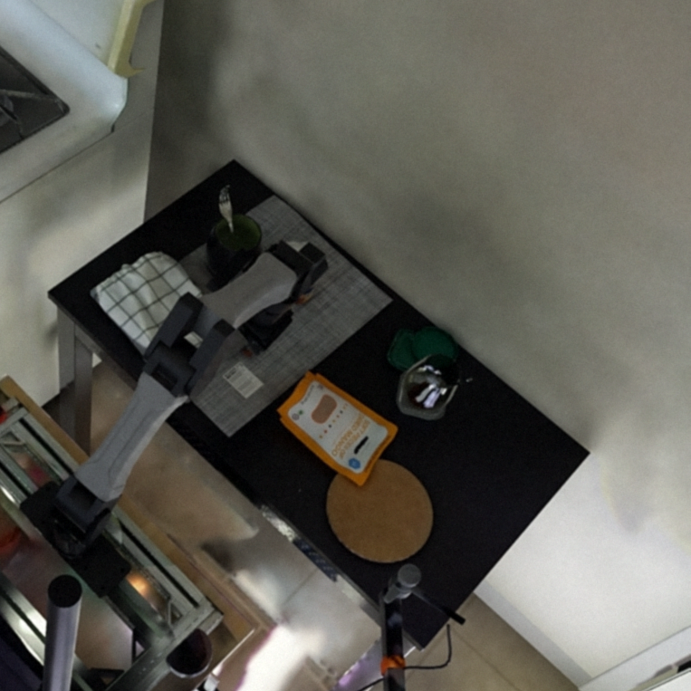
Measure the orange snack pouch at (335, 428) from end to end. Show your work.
Real size: about 18.5 cm
Opposite edges: (289, 397), (378, 456)
Size in pixels = sqrt((378 - 289)^2 + (456 - 397)^2) = 107 px
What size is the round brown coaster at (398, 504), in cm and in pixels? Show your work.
Real size: about 15.0 cm
Opposite edges: (367, 477), (397, 561)
Size in pixels = sqrt((397 - 367)^2 + (561 - 477)^2) = 89 px
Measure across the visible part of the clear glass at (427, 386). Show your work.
Real size: about 11.0 cm
Opposite edges: (416, 410), (444, 354)
Size in pixels = sqrt((444 - 416)^2 + (410 - 354)^2) = 63 px
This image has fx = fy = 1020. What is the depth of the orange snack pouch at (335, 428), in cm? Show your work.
Depth = focal length * real size / size in pixels = 1020 * 18.5 / 107 = 176.4 cm
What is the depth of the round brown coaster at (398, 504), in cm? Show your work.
Depth = focal length * real size / size in pixels = 1020 * 15.0 / 89 = 171.9 cm
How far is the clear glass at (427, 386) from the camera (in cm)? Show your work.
Depth = focal length * real size / size in pixels = 1020 * 11.0 / 63 = 178.1 cm
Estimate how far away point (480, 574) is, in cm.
167.8
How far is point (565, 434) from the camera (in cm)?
184.1
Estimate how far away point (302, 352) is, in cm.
185.9
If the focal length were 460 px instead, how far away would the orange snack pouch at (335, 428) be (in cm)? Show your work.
Depth = focal length * real size / size in pixels = 460 * 18.5 / 107 = 79.5 cm
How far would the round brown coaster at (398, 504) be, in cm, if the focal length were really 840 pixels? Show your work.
Depth = focal length * real size / size in pixels = 840 * 15.0 / 89 = 141.6 cm
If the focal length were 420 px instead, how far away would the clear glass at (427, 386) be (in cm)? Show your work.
Depth = focal length * real size / size in pixels = 420 * 11.0 / 63 = 73.3 cm
